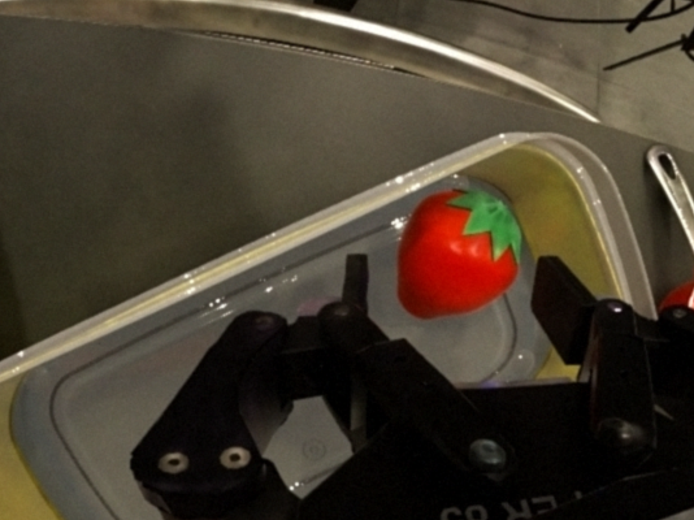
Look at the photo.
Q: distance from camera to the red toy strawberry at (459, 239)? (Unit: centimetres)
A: 15.8 centimeters
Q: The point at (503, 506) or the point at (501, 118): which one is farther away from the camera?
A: The point at (501, 118)
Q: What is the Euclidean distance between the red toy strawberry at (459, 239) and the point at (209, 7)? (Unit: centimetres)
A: 19.5 centimeters
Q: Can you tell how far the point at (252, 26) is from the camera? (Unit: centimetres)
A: 26.1 centimeters
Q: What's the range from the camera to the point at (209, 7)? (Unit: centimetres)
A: 24.7 centimeters
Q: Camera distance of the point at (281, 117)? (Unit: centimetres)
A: 18.7 centimeters
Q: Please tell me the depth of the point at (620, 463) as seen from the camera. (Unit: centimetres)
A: 7.1 centimeters
